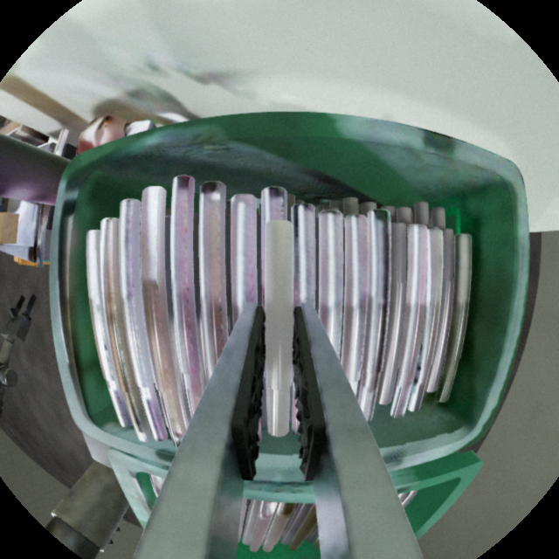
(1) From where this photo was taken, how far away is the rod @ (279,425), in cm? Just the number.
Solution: 8.0
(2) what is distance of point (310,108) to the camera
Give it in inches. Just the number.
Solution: 5.7
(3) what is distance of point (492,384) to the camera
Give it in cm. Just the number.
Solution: 9.7
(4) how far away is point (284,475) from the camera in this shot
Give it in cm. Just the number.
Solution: 10.3
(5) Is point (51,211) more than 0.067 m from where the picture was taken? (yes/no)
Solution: Yes.
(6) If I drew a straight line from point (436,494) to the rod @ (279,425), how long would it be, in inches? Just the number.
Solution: 8.8
